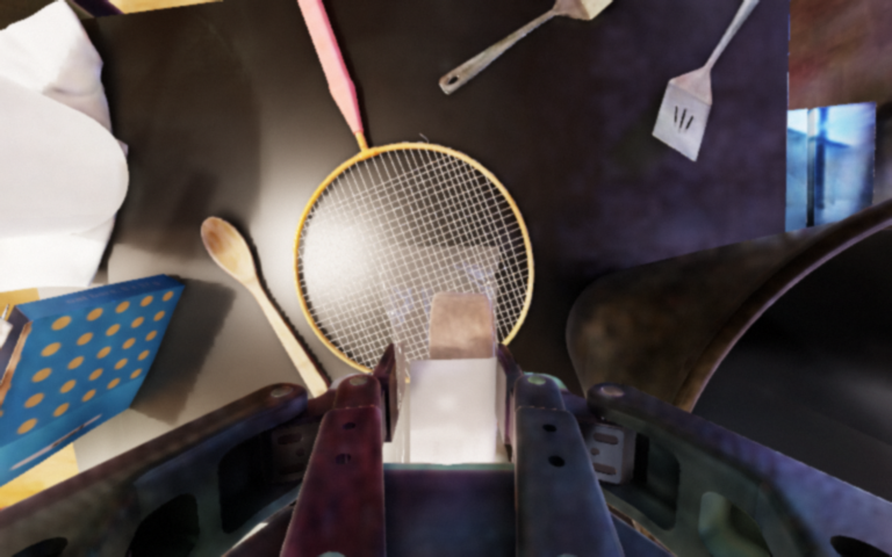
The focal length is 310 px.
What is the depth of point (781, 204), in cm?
37.0
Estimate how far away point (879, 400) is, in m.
0.24
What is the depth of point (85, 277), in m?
0.40
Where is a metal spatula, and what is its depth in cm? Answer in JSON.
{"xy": [479, 64], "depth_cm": 36.4}
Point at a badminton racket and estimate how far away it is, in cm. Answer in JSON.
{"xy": [332, 62], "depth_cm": 35.2}
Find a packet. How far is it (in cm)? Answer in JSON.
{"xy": [454, 391], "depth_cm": 11.2}
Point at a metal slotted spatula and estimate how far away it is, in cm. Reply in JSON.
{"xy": [696, 103], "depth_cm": 35.5}
